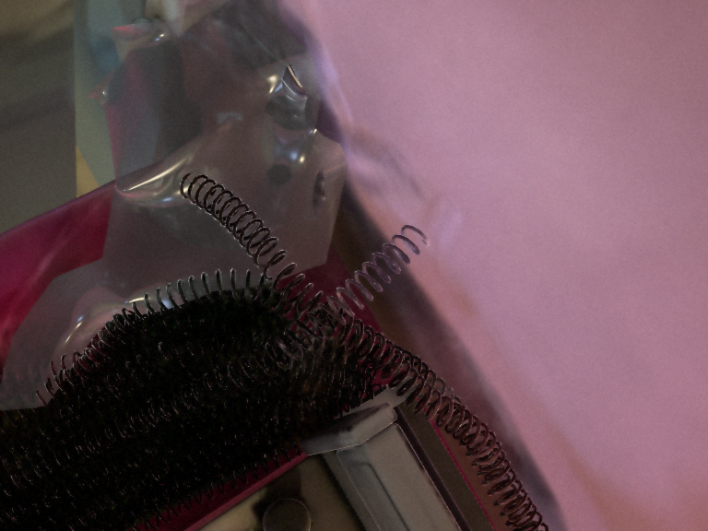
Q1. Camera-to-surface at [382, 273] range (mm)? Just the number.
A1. 363

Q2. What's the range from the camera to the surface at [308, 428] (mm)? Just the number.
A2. 425

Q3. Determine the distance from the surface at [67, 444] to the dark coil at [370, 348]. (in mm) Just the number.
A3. 154

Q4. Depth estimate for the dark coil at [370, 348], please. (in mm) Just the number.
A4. 376

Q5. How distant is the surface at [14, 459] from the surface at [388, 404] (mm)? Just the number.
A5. 197

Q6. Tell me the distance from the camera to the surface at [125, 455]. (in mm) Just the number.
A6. 384

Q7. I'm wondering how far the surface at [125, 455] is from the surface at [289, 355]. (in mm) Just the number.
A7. 100

